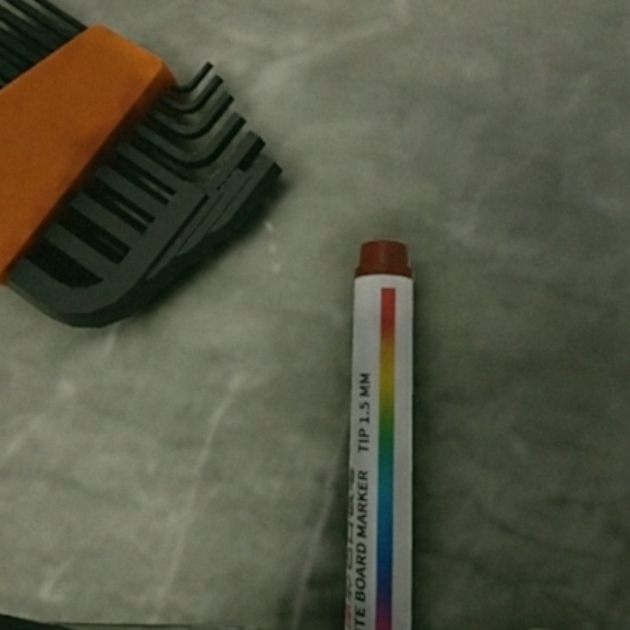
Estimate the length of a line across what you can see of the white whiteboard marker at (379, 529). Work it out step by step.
Real span ≈ 1.0 cm
Edges: (348, 529), (411, 529)
Span in pixels = 411 - 348 = 63 px
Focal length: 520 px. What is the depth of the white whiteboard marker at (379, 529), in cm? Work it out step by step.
Distance from the camera = focal length × real span / span in pixels = 520 × 1.0 / 63 = 8.3 cm
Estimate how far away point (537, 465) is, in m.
0.092
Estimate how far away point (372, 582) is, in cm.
7.9
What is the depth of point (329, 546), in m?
0.090
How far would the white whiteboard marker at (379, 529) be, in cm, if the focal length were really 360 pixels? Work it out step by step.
Distance from the camera = focal length × real span / span in pixels = 360 × 1.0 / 63 = 5.7 cm
